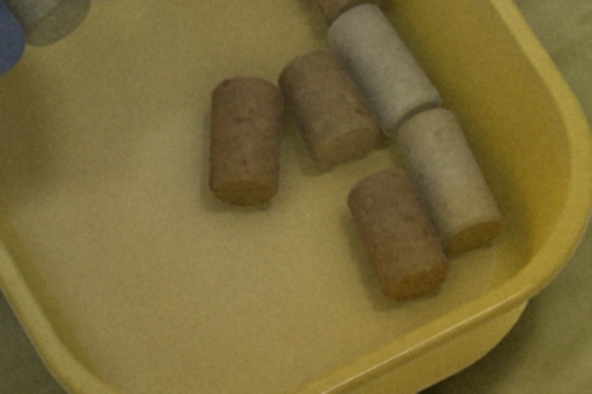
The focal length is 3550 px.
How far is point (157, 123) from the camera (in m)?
1.061
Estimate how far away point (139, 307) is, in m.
1.032
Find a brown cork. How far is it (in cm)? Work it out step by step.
Position in the image: (240, 114)
Edge pixels: (243, 206), (247, 76)
Apparent size = sqrt((247 - 243)**2 + (206 - 76)**2) = 130 px
Physical size ~ 3.8 cm
Distance = focal length * physical size / apparent size = 3550 * 3.8 / 130 = 103.8 cm
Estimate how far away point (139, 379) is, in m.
1.021
